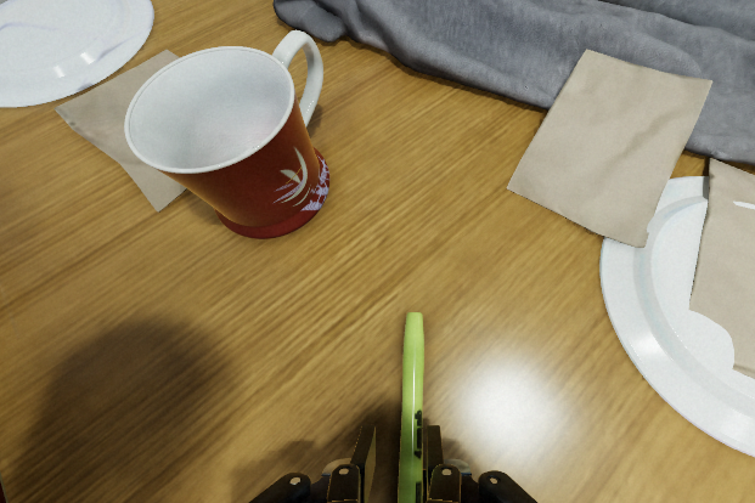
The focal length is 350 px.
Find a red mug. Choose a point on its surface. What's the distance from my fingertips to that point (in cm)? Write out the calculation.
Where the fingertips would meet: at (401, 444), depth ~ 18.8 cm
Red mug: at (241, 109), depth ~ 25.2 cm
Ahead = object depth - fingertip depth = 25.2 - 18.8 = 6.4 cm
Right of the fingertips ~ -11.8 cm
Down from the fingertips ~ -19.8 cm
Straight-line distance = sqrt(ahead**2 + right**2 + down**2) = sqrt(6.4**2 + (-11.8)**2 + (-19.8)**2) = 23.9 cm
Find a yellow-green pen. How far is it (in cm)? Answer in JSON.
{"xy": [411, 479], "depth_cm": 18.5}
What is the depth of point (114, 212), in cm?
27.0
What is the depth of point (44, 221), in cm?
26.7
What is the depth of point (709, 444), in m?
0.203
